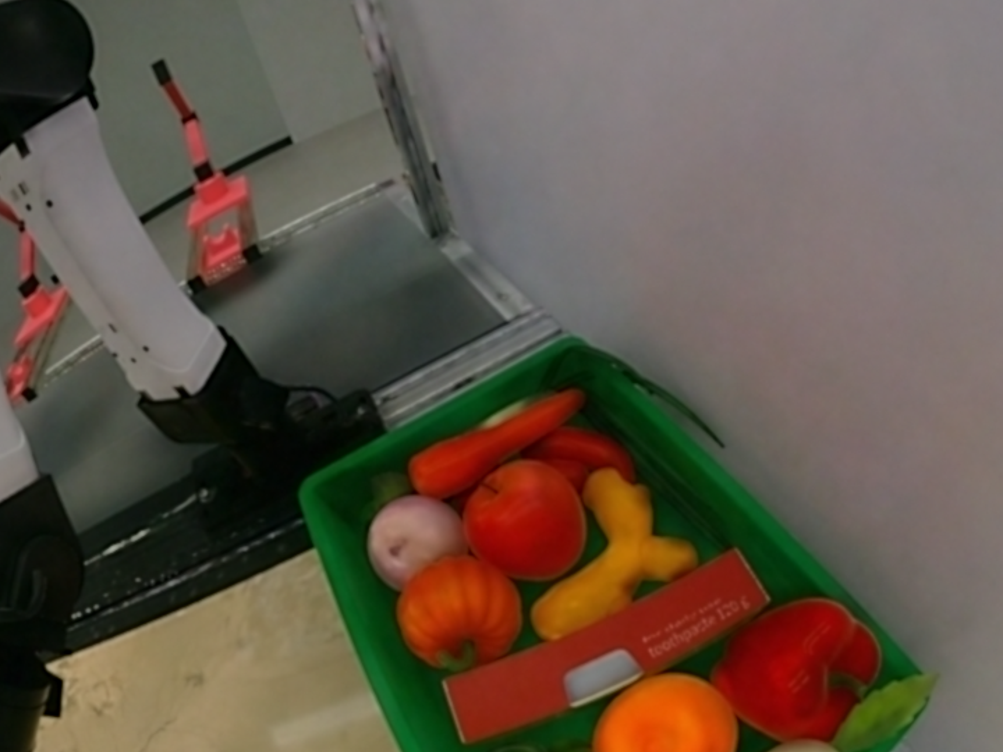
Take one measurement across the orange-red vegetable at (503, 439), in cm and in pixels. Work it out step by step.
Physical size ≈ 17.2 cm
Edges: (374, 504), (585, 399)
Size in the image = √((585 − 374)² + (504 − 399)²) = 236 px
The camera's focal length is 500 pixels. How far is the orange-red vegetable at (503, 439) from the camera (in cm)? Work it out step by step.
Distance from the camera = focal length × physical size ÷ size in the image = 500 × 17.2 ÷ 236 = 36.4 cm
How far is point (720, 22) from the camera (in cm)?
15.4
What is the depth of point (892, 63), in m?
0.099
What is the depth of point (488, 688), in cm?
23.1
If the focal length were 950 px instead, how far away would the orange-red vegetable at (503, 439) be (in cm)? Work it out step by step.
Distance from the camera = focal length × physical size ÷ size in the image = 950 × 17.2 ÷ 236 = 69.2 cm
